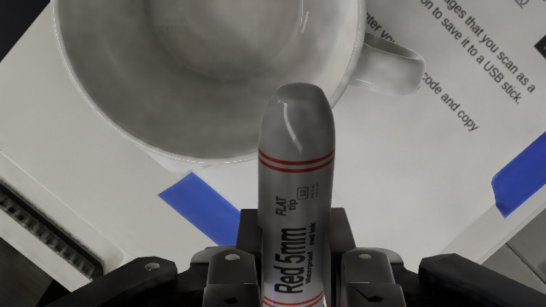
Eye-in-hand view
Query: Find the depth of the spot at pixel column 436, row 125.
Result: About 34.4 cm
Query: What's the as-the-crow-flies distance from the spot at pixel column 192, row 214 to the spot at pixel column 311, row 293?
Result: About 17.3 cm
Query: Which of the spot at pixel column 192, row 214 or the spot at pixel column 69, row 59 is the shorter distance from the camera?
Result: The spot at pixel column 69, row 59
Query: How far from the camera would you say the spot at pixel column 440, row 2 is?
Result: About 32.6 cm
